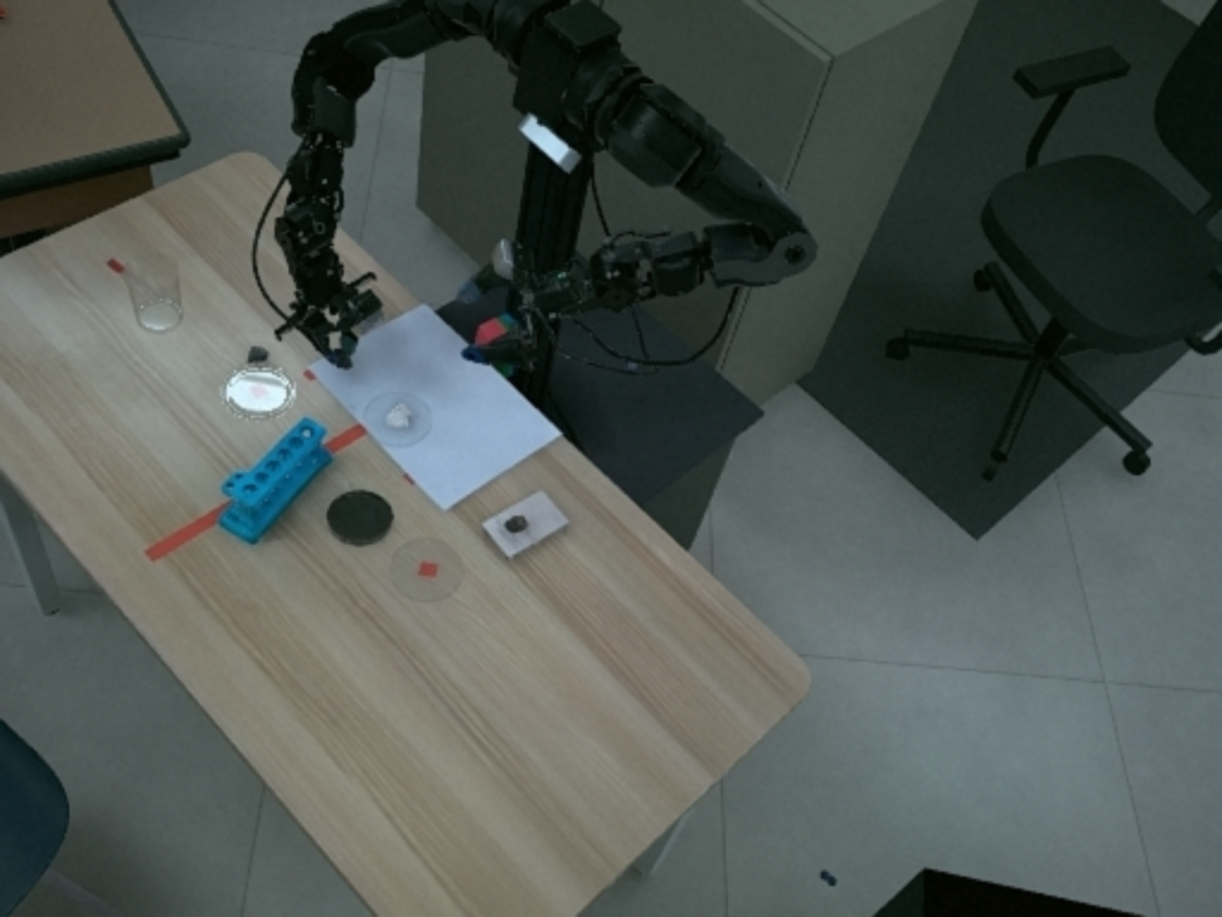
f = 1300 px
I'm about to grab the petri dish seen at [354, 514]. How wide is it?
0.3 feet

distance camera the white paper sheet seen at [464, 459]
5.7 feet

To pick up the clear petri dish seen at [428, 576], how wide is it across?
0.3 feet

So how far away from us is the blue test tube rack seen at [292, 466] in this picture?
5.3 feet

